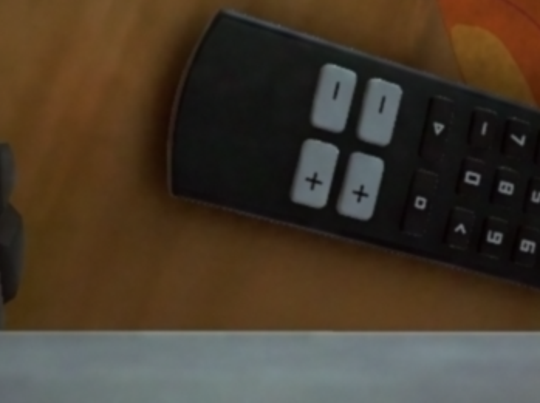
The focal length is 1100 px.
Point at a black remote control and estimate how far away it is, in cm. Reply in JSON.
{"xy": [424, 189], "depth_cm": 21.8}
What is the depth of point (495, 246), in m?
0.224
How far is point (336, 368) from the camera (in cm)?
6.5
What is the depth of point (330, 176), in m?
0.212
